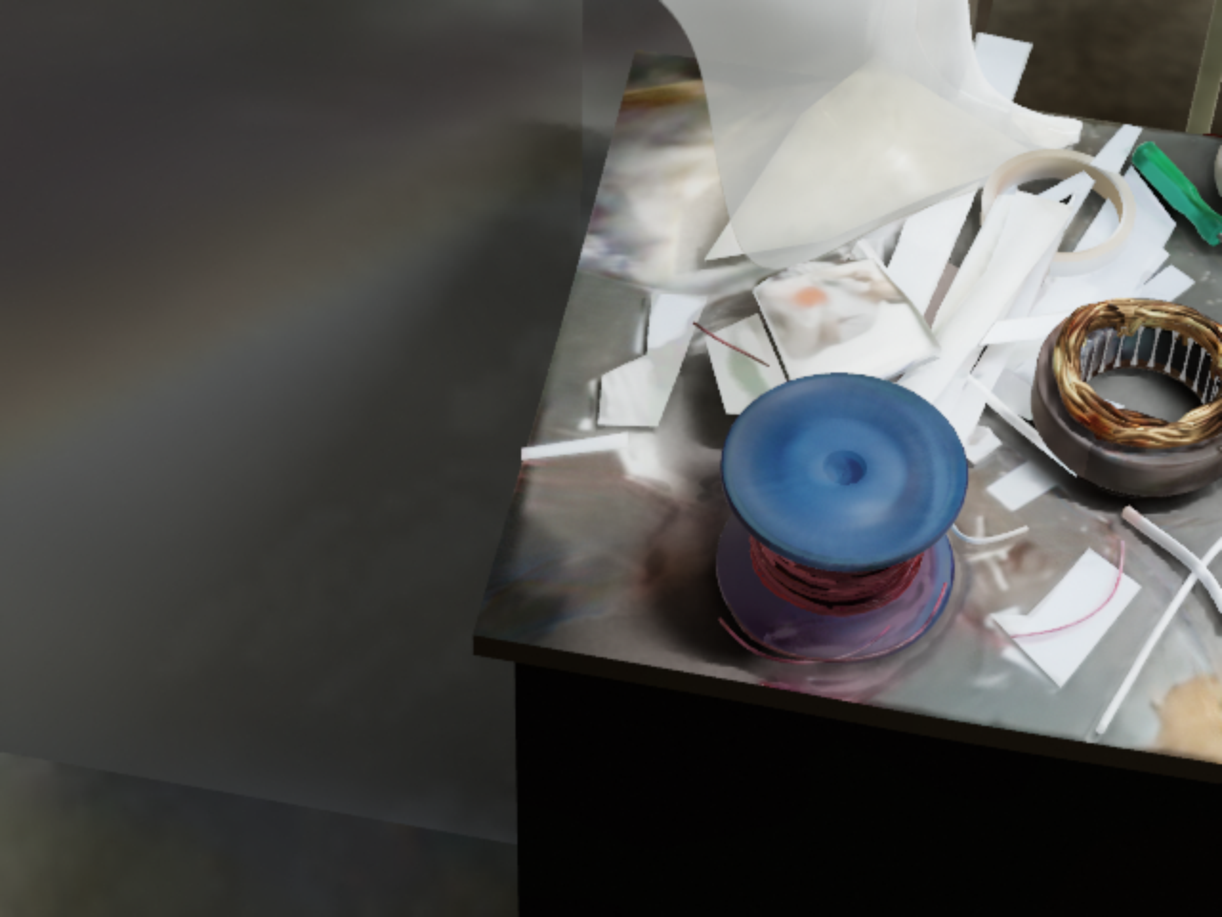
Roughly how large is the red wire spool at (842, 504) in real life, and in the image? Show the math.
Real size ≈ 17.0 cm
Opposite edges: (836, 664), (848, 372)
Size in pixels = √((848 - 836)² + (664 - 372)²) = 292 px
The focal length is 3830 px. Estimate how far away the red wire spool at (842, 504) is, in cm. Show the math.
Distance from the camera = focal length × real size / size in pixels = 3830 × 17.0 / 292 = 223.0 cm
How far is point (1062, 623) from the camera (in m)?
2.243
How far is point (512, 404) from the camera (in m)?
2.898
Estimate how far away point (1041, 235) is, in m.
2.385
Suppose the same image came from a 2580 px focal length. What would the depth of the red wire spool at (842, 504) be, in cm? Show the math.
Distance from the camera = focal length × real size / size in pixels = 2580 × 17.0 / 292 = 150.2 cm
